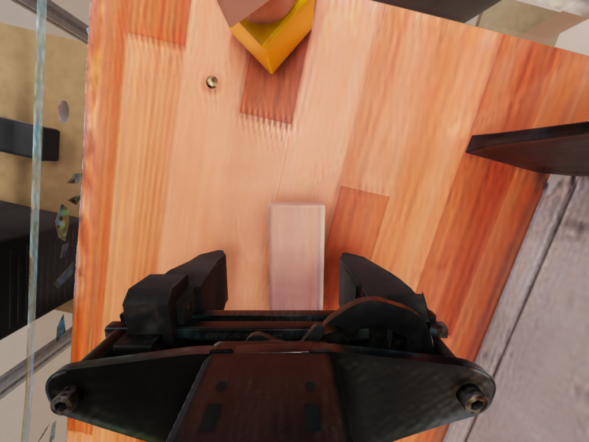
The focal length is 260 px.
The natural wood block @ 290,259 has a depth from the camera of 137 mm.
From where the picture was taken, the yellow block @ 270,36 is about 104 mm away.
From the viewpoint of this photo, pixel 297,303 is 141 mm away.
